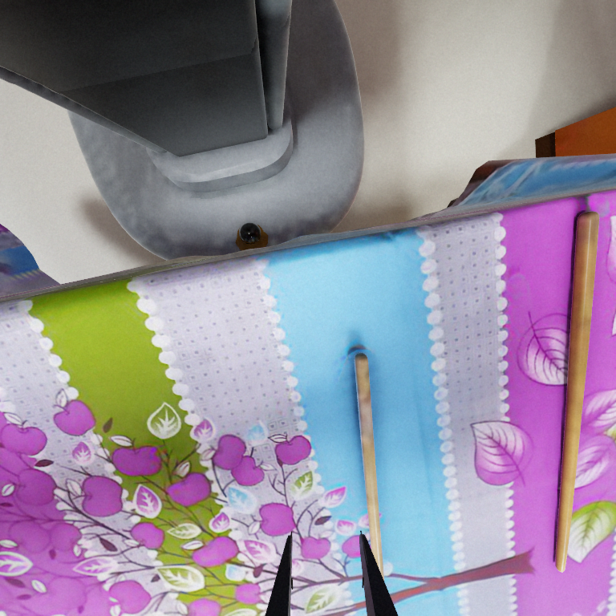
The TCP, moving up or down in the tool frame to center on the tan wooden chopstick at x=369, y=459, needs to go 1.9cm down.
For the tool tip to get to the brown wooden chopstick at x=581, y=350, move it 13.6cm right, 3.9cm up and 6.1cm forward.
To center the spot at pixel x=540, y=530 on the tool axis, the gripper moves 14.9cm right and 9.3cm down.
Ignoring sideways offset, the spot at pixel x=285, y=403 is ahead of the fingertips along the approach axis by 5.3cm.
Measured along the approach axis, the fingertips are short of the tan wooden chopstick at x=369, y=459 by 4.7cm.
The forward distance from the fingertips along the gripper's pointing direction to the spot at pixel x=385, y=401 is 5.8cm.
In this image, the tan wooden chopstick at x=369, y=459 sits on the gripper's right.
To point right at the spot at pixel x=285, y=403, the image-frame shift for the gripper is up.
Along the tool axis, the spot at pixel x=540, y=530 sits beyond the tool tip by 5.8cm.
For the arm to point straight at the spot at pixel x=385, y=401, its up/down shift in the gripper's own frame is 0.9cm up.
